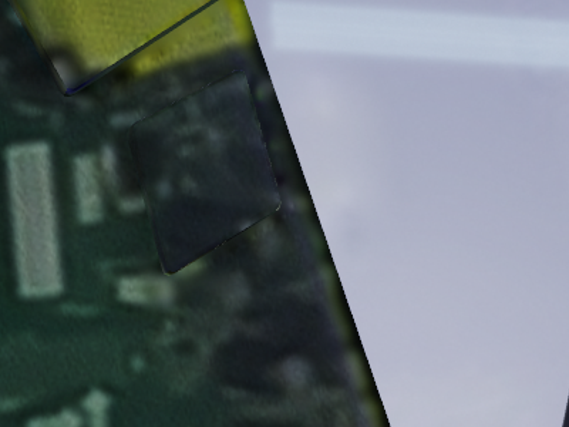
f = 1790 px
Point (174, 266) — depth?
A. 14 in
B. 21 in
A

Point (181, 272) — depth?
A. 3 in
B. 9 in
C. 14 in
D. 5 in
C

Point (140, 417) — depth?
A. 54 in
B. 14 in
C. 27 in
D. 7 in
B

Point (202, 377) — depth?
A. 4 in
B. 2 in
C. 7 in
D. 14 in
D

